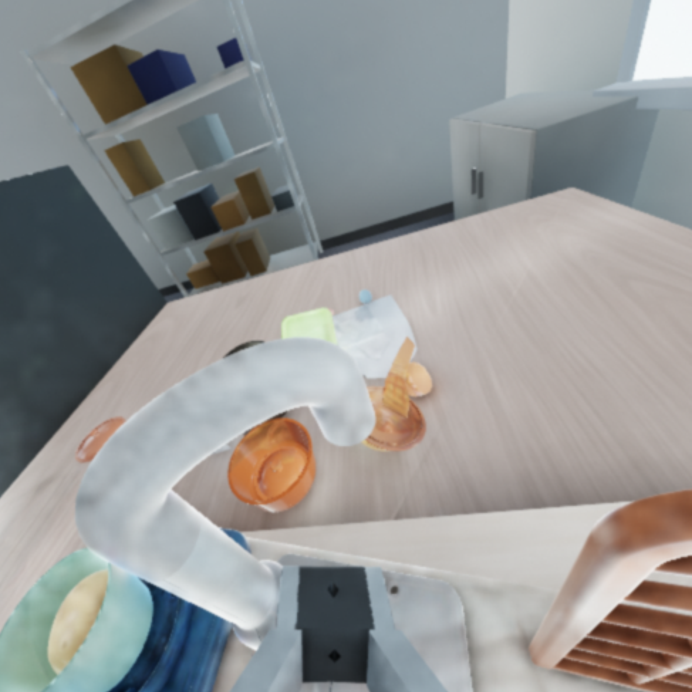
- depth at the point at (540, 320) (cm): 42.5
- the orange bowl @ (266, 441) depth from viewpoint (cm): 35.7
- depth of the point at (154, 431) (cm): 5.8
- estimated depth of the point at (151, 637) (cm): 15.6
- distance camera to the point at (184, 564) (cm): 7.6
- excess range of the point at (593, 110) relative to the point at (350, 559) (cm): 97.2
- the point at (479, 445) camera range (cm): 32.1
